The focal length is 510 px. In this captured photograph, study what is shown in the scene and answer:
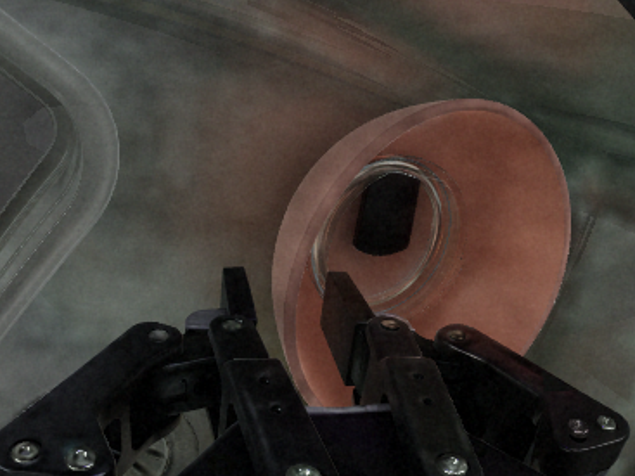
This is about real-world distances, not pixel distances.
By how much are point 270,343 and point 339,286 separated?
0.12 m

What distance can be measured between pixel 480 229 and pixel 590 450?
0.18m

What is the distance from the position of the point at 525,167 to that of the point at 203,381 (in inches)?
6.94

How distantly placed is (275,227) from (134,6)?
4.73 inches

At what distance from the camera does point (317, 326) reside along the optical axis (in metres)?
0.24

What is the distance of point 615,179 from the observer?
29.2cm

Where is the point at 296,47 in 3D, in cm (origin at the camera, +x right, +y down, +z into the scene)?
(-0.7, -8.3, 21.3)

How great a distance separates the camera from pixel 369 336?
129mm

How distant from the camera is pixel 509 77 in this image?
0.710 ft

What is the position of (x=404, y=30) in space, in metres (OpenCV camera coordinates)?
(0.040, -0.088, 0.206)

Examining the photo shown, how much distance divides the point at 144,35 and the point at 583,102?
192 mm

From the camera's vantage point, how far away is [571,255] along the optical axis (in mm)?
322

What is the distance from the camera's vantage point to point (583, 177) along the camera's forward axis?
12.32 inches

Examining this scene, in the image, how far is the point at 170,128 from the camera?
0.20m

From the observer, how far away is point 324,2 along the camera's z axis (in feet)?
0.64

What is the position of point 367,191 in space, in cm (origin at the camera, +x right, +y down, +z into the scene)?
(2.3, -2.1, 23.4)

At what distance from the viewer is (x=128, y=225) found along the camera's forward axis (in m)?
0.21

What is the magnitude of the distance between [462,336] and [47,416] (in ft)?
0.33
